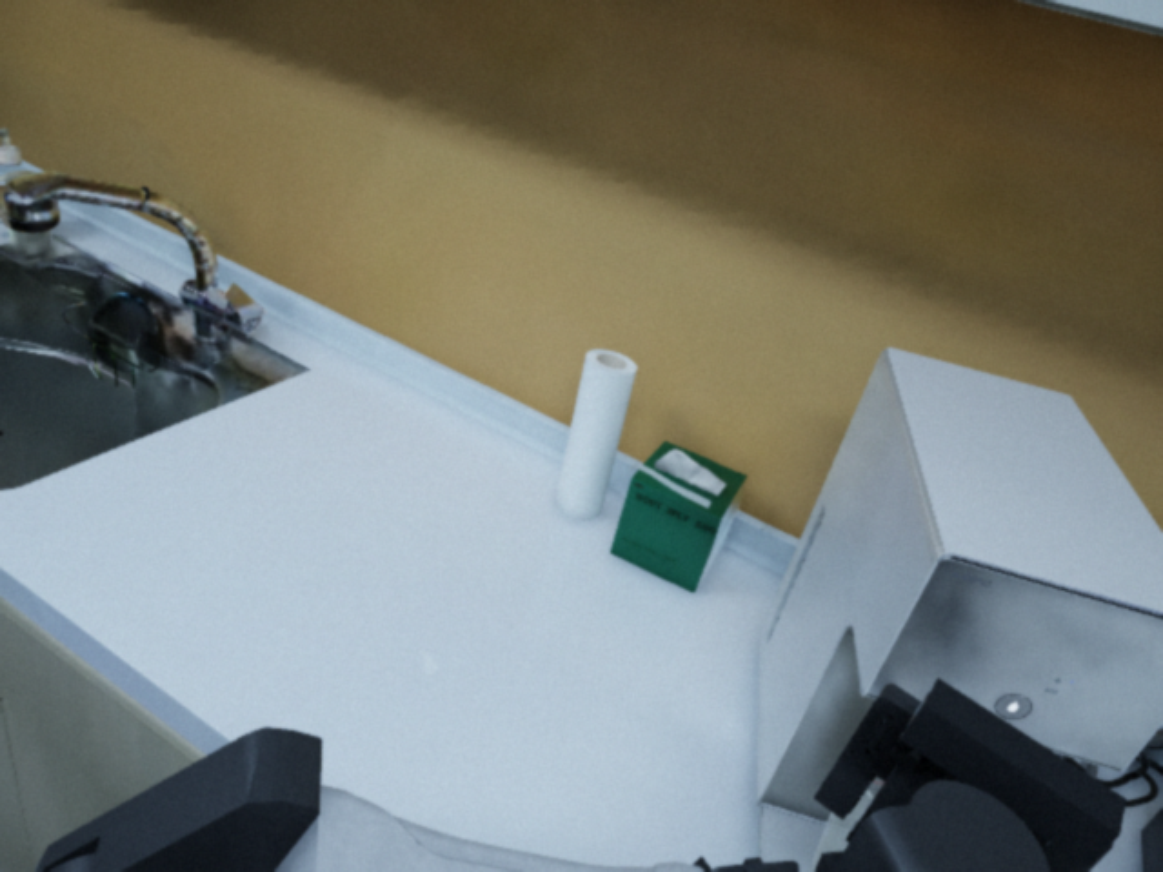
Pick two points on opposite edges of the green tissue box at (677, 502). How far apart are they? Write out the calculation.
Real size ~ 15.9 cm
Endpoints: (648, 571), (699, 454)
Apparent size = sqrt((699 - 648)**2 + (571 - 454)**2) = 128 px
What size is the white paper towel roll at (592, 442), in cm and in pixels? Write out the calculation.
Real size ~ 22.5 cm
Endpoints: (574, 519), (614, 350)
Apparent size = sqrt((614 - 574)**2 + (519 - 350)**2) = 174 px
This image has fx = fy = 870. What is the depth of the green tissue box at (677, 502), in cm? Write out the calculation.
Depth = focal length * real size / apparent size = 870 * 15.9 / 128 = 108.1 cm
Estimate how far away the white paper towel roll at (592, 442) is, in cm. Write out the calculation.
Depth = focal length * real size / apparent size = 870 * 22.5 / 174 = 112.5 cm
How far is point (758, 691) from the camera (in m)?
0.913
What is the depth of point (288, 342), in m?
1.357
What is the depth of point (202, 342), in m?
1.336
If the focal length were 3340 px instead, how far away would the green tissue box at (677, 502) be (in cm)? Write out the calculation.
Depth = focal length * real size / apparent size = 3340 * 15.9 / 128 = 414.9 cm
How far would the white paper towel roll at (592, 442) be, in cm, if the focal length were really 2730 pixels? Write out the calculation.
Depth = focal length * real size / apparent size = 2730 * 22.5 / 174 = 353.0 cm
